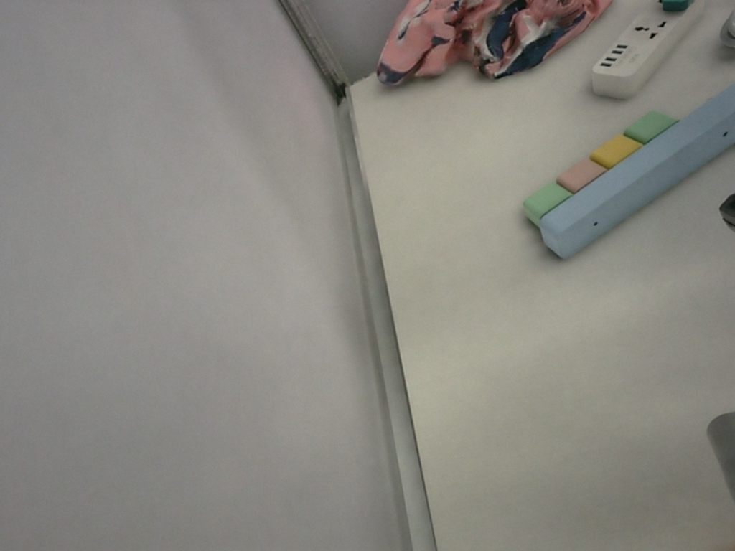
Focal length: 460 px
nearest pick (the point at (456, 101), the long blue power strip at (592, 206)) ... The long blue power strip at (592, 206).
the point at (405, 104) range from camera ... 72 cm.
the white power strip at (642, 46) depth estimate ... 53 cm.
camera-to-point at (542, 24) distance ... 62 cm.
